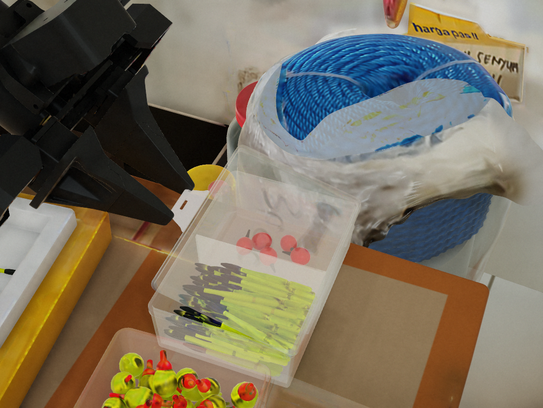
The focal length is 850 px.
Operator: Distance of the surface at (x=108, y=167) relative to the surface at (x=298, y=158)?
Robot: ~19.6 centimeters
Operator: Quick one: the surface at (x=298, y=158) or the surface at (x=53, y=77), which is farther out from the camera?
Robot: The surface at (x=298, y=158) is farther.
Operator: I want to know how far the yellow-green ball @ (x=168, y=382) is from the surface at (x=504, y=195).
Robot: Roughly 31.7 centimeters.
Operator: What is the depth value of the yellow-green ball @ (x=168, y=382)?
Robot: Around 45.6 centimeters.
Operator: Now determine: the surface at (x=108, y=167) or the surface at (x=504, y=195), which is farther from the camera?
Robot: The surface at (x=504, y=195).
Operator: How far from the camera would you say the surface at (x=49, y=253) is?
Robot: I'd say 51.4 centimeters.
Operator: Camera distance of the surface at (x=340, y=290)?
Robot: About 54.4 centimeters from the camera.
